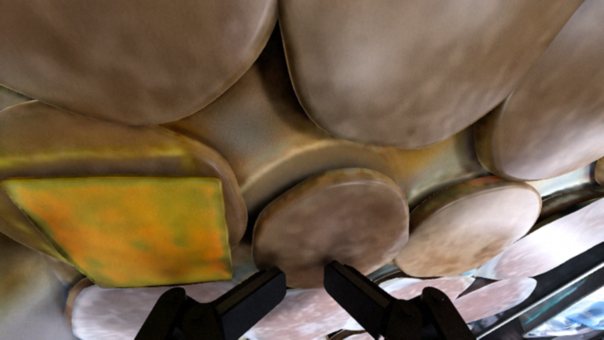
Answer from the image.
Q1. Give me the direct distance from pixel 401,243 to the yellow cheese slice at 92,219. Measure in inches.
A1. 6.3 inches

Q2. Range to the yellow cheese slice at 92,219 in inches?
A2. 3.1 inches

Q3. How far is pixel 517,215 from where the picture was taken in inches?
A3. 4.9 inches

Q4. Calculate the distance from pixel 565,94 to pixel 86,330. Measure in inches.
A4. 11.6 inches

Q5. Has the cooked patty at 476,227 got more than 9 inches of space between it and the camera? Answer yes or no.
A5. no

Q6. Between the flat round disc at 507,299 and pixel 504,74, which is nearer the lens?
A6. pixel 504,74

Q7. Which sits further from the lens, pixel 565,94 or pixel 480,200?
A7. pixel 480,200

